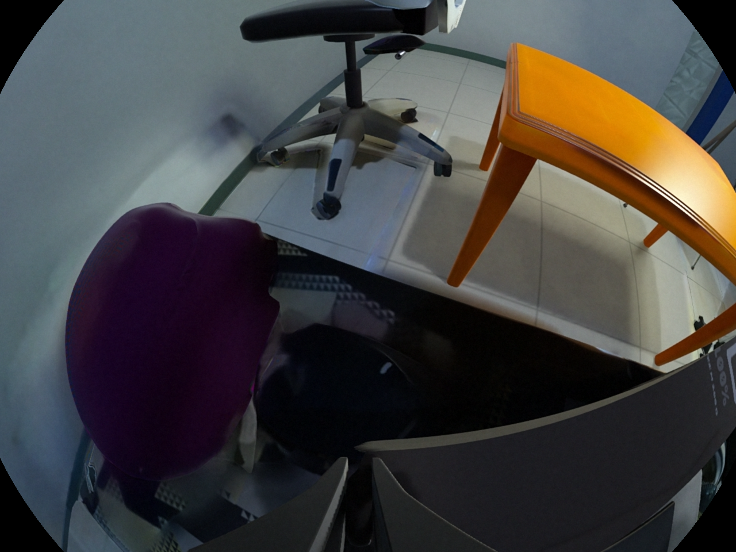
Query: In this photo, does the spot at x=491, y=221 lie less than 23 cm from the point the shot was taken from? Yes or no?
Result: no
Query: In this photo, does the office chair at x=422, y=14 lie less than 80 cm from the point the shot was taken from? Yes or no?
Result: yes
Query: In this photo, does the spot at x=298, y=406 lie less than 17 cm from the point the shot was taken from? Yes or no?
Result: no
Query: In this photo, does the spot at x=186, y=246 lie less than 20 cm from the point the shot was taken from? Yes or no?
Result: no
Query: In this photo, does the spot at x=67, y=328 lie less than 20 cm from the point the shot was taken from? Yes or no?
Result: no
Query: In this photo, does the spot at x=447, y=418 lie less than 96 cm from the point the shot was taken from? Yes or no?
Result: yes
